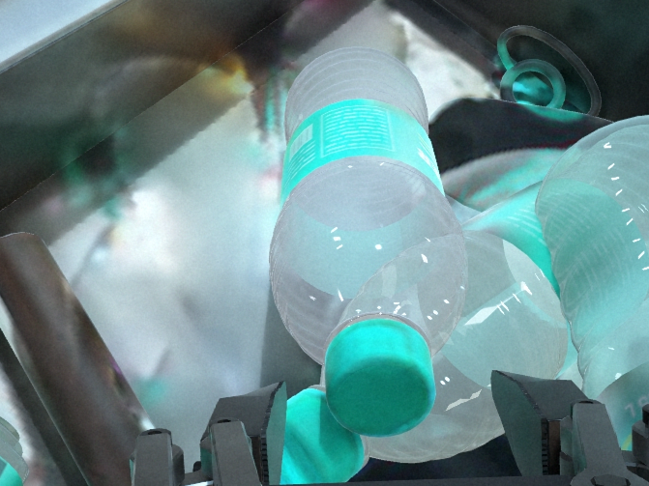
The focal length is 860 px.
(1) Is the plastic bottle near (359, 105) nearer than 50 centimetres to the camera or not?
Solution: Yep.
(2) how much further back is the linked rings near (501, 44) compared to the point at (162, 386)
A rough figure will do.
Solution: 14 centimetres.
(3) Tell me how far it is between the plastic bottle near (359, 105) and the brown pipe near (11, 273). A rough figure will do.
Solution: 15 centimetres.
(4) Give me the range from the camera to the brown pipe near (11, 273). A rough figure will do.
Solution: 32 centimetres.
(5) Find the distance between the point at (200, 179) and the camera. A rough figure will do.
Solution: 40 centimetres.
(6) Need depth of the point at (312, 457) from the camera. A rough figure will do.
Solution: 24 centimetres.
